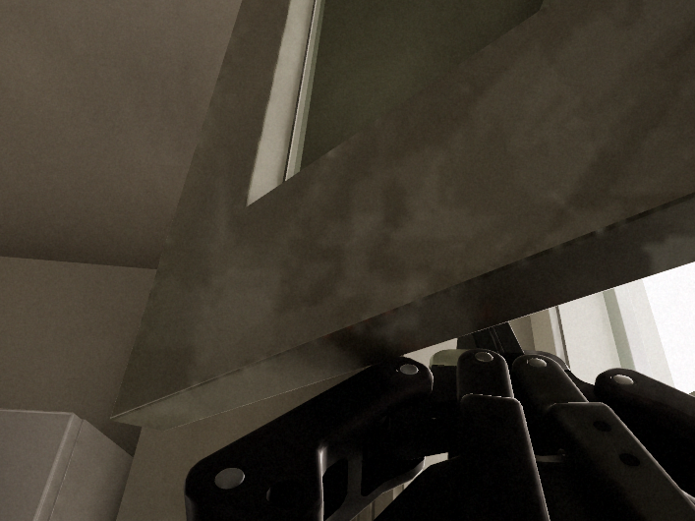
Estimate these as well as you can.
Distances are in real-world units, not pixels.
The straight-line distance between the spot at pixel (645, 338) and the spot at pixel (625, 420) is 107 centimetres.
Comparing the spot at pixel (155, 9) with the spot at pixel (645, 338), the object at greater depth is the spot at pixel (155, 9).
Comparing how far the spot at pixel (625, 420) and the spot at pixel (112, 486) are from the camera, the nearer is the spot at pixel (625, 420).
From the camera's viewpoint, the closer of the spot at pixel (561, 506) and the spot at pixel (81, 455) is the spot at pixel (561, 506).
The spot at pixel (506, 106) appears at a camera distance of 10 centimetres.
